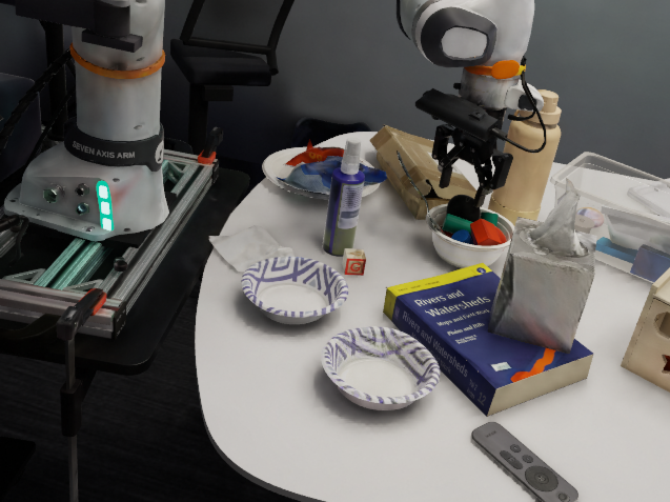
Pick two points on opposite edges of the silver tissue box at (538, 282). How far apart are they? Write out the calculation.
Physical span ~ 11.4 cm
Edge pixels: (501, 272), (587, 297)
Span in pixels = sqrt((587 - 501)**2 + (297 - 272)**2) = 90 px
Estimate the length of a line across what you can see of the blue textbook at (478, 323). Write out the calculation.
Physical span ~ 24.5 cm
Edge pixels: (431, 276), (548, 393)
Span in pixels = sqrt((548 - 431)**2 + (393 - 276)**2) = 165 px
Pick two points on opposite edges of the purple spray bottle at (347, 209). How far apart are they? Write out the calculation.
Physical span ~ 5.0 cm
Edge pixels: (328, 207), (359, 211)
Span in pixels = sqrt((359 - 328)**2 + (211 - 207)**2) = 31 px
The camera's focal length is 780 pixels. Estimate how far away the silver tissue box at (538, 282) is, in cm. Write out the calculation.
Distance = focal length * physical span / span in pixels = 780 * 11.4 / 90 = 98.8 cm
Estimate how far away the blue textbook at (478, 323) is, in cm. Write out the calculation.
Distance = focal length * physical span / span in pixels = 780 * 24.5 / 165 = 115.8 cm
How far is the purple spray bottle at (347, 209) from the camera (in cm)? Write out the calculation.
Distance = focal length * physical span / span in pixels = 780 * 5.0 / 31 = 125.8 cm
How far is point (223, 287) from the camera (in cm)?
112.4
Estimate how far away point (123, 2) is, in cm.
62.3
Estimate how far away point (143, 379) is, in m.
2.054
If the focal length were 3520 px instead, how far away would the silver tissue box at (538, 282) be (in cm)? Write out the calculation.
Distance = focal length * physical span / span in pixels = 3520 * 11.4 / 90 = 445.9 cm
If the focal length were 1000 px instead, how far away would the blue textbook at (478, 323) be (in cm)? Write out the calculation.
Distance = focal length * physical span / span in pixels = 1000 * 24.5 / 165 = 148.5 cm
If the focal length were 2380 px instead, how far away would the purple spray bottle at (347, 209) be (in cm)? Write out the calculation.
Distance = focal length * physical span / span in pixels = 2380 * 5.0 / 31 = 383.9 cm
